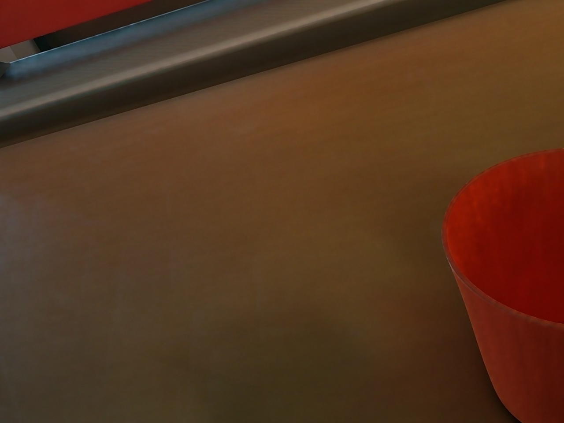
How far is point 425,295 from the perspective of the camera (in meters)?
0.260

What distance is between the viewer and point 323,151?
1.238 feet

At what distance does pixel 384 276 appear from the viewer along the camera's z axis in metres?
0.276

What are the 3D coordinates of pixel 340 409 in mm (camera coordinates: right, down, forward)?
(24, 83, 228)

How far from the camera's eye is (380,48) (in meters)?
0.474

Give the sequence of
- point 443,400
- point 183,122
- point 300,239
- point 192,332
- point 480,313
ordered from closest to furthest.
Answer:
point 480,313, point 443,400, point 192,332, point 300,239, point 183,122

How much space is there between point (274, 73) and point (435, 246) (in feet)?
0.893

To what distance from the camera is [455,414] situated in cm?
21.3

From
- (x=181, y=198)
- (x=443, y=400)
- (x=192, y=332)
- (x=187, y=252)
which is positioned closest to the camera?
(x=443, y=400)

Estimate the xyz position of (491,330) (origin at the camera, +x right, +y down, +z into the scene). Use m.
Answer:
(0.063, 0.036, 0.163)

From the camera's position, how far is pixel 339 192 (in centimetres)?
33.8

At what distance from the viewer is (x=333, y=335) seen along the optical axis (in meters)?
0.258

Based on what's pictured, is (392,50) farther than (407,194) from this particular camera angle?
Yes

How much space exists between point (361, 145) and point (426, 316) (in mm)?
152

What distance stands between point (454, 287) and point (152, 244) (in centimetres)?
19.1

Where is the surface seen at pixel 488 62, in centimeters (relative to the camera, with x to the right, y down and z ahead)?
(15.4, -11.1, 40.5)

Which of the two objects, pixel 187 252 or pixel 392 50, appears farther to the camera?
pixel 392 50

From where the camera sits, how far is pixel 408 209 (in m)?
0.309

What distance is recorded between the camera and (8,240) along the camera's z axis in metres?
0.407

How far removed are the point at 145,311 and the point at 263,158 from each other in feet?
0.469

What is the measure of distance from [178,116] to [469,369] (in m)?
0.344

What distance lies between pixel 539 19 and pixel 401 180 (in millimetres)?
216

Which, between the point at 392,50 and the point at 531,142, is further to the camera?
the point at 392,50
